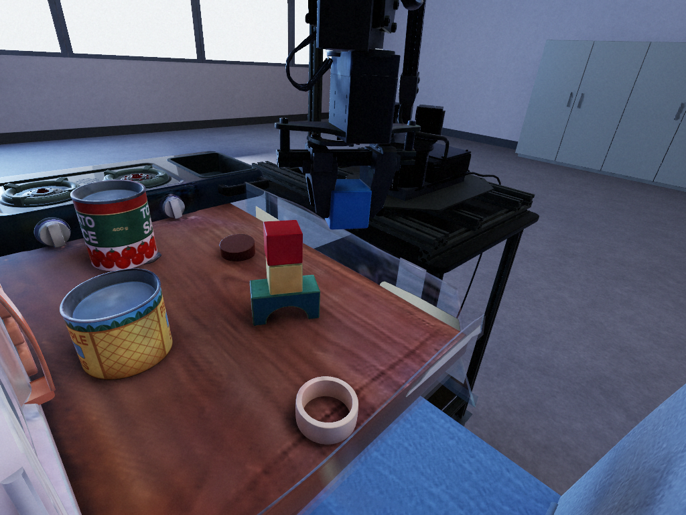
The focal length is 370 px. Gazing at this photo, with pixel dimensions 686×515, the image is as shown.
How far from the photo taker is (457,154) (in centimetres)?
64.0

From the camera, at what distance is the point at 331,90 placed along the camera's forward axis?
241 mm

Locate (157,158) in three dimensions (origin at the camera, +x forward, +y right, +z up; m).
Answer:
(0.648, -0.325, 0.173)

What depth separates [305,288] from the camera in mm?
336

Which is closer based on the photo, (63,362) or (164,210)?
(63,362)

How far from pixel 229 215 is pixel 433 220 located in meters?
0.353

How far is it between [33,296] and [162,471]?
0.819 feet

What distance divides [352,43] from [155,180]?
0.430 metres

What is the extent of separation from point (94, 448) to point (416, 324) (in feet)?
0.849

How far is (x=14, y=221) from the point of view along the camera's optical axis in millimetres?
409

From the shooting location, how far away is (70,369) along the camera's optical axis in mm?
278

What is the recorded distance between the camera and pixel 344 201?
262 millimetres

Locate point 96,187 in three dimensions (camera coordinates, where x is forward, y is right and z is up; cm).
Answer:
(40.6, -27.1, 7.7)

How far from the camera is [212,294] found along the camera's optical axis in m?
0.374

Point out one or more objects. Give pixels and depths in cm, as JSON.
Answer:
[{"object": "round block", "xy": [246, 243], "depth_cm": 44.1}, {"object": "stove knob", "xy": [60, 233], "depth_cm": 42.8}, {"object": "ring", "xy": [318, 388], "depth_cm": 26.4}, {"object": "red cube", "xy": [282, 247], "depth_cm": 30.5}, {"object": "blue cube", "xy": [349, 195], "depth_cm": 26.1}, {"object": "arch block", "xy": [311, 302], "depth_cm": 33.7}]

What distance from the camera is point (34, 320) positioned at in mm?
323

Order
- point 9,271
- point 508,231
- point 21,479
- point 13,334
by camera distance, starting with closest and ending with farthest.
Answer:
point 21,479 < point 13,334 < point 9,271 < point 508,231

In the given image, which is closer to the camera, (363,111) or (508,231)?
(363,111)
